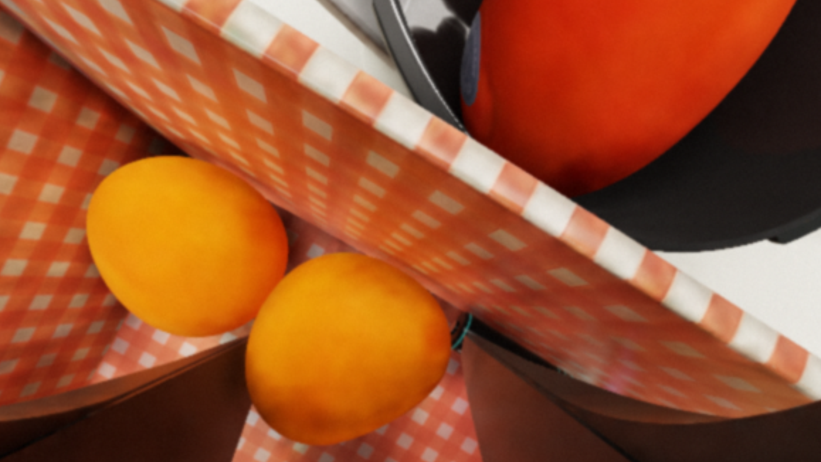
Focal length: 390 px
The real width of the small orange fruit toy at x=360, y=316 is roughly 2 inches.
